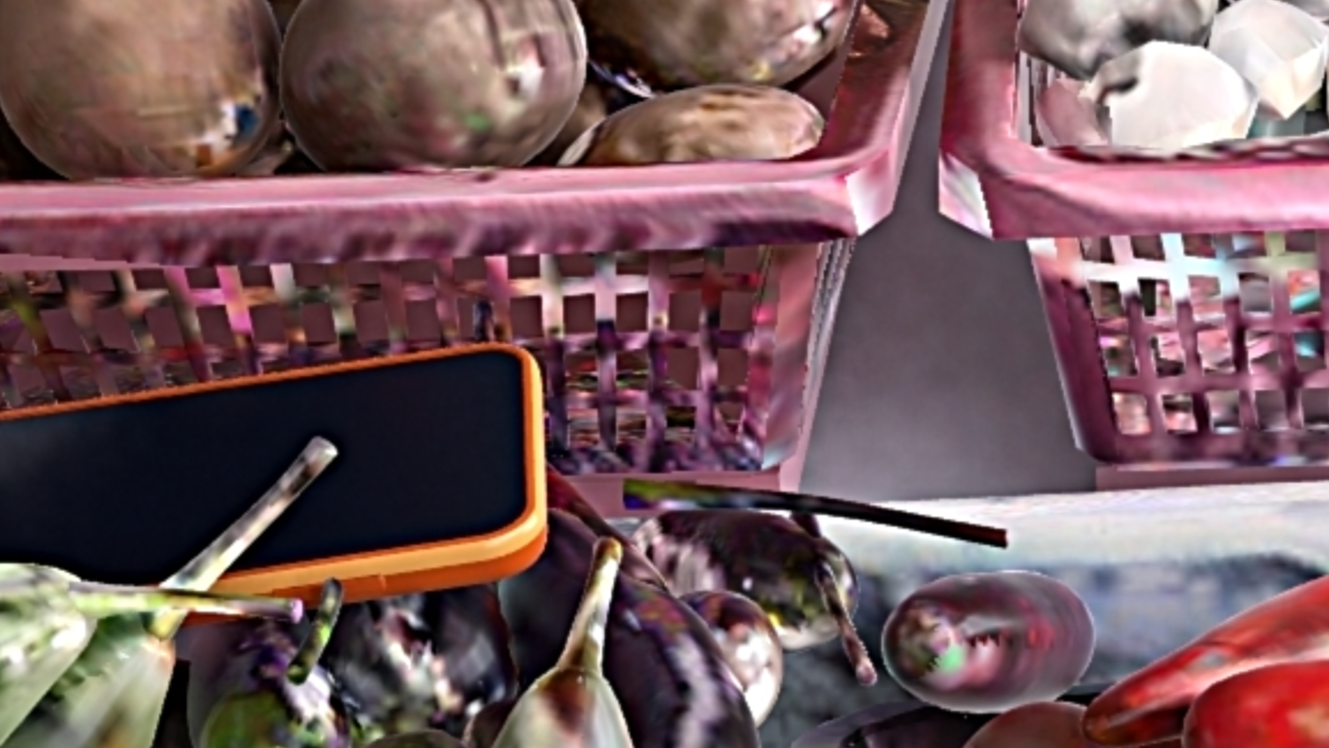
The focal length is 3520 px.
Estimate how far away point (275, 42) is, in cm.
81.7
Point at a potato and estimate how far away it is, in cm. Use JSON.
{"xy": [395, 40], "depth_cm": 78.8}
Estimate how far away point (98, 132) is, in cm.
79.6
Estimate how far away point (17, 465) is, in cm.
72.8
